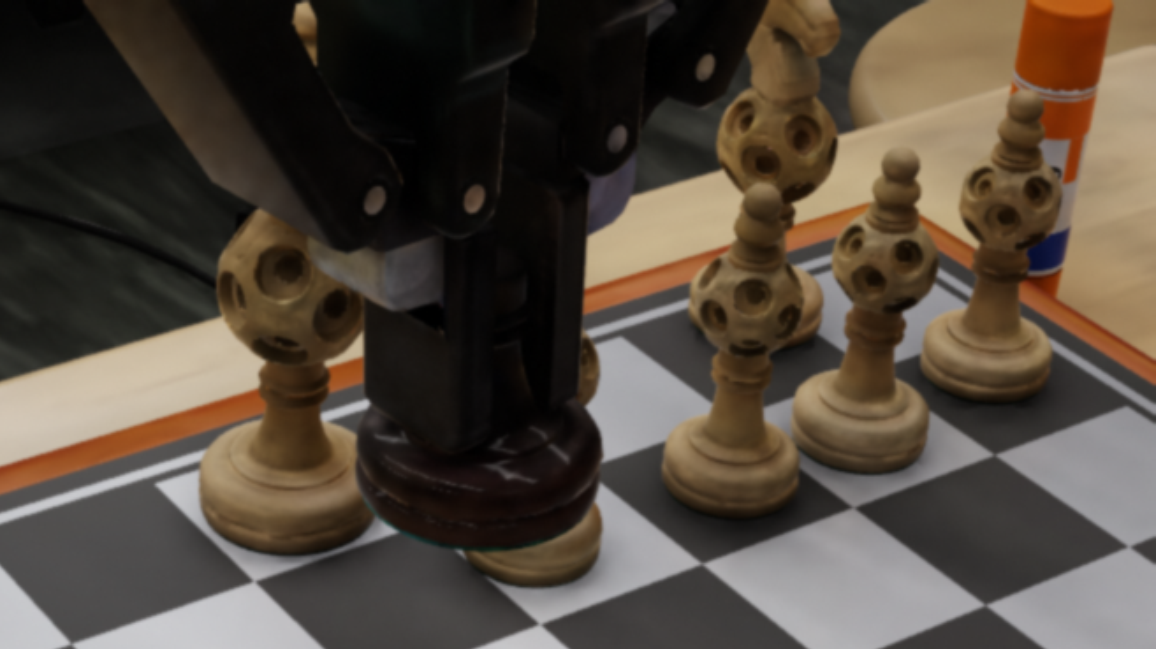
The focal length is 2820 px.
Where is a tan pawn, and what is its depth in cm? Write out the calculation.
Location: (991, 331)
Opposite edges: (983, 404), (1001, 119)
Size in pixels = sqrt((1001 - 983)^2 + (404 - 119)^2) = 286 px
True size: about 6.3 cm
Distance from the camera = focal length * true size / size in pixels = 2820 * 6.3 / 286 = 62.1 cm
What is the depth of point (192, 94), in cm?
34.8
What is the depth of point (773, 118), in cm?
59.9
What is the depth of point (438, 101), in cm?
36.6
